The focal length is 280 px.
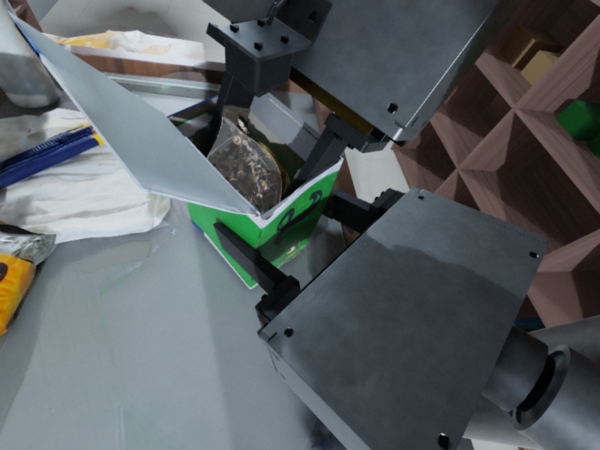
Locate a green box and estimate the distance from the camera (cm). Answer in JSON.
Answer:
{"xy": [126, 122], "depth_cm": 10.4}

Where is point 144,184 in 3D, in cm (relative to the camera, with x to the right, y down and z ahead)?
(-4.2, -1.1, 7.5)

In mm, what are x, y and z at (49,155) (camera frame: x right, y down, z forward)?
(-244, -67, 269)

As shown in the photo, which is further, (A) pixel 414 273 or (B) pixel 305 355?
(A) pixel 414 273

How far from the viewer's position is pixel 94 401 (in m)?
0.19

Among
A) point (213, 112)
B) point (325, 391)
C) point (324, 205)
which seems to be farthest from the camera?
point (324, 205)

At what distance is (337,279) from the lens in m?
0.15

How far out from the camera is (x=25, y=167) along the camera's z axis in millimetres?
258

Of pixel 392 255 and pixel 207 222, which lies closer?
pixel 392 255

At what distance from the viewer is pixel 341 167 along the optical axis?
335 millimetres

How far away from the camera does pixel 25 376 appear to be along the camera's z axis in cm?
19.4

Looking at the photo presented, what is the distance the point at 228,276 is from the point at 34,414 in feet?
0.51

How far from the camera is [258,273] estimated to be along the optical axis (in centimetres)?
17.5

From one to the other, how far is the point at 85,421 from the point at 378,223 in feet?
0.78

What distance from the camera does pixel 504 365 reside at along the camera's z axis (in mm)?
118

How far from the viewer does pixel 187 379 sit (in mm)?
210

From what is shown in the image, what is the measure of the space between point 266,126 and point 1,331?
0.803 ft

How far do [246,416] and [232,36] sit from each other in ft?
0.79
